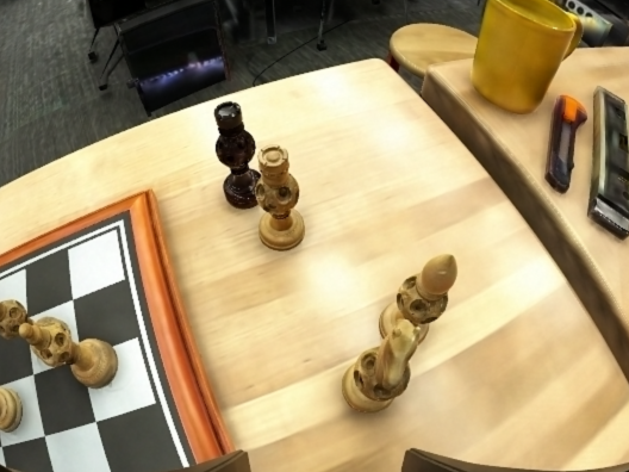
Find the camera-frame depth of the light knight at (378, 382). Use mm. 145 mm
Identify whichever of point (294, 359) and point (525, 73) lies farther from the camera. point (525, 73)
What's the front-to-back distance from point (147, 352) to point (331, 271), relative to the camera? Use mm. 49 mm
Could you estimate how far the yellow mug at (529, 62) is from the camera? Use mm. 265 mm
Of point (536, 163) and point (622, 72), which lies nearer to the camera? point (536, 163)
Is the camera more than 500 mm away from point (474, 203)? no
